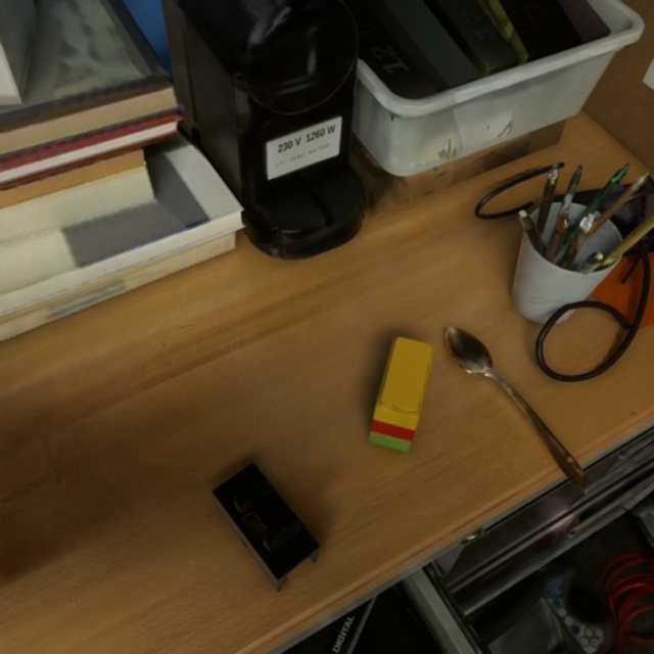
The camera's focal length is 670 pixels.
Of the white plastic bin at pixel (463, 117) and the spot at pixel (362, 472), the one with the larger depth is the white plastic bin at pixel (463, 117).
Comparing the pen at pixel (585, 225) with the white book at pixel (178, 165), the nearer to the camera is the pen.
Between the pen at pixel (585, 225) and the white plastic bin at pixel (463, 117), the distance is 17 centimetres.
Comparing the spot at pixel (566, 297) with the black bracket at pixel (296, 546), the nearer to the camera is the black bracket at pixel (296, 546).
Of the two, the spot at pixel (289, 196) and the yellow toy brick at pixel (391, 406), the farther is the spot at pixel (289, 196).
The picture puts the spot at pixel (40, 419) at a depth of 52 centimetres.
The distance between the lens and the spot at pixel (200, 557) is 46 centimetres.
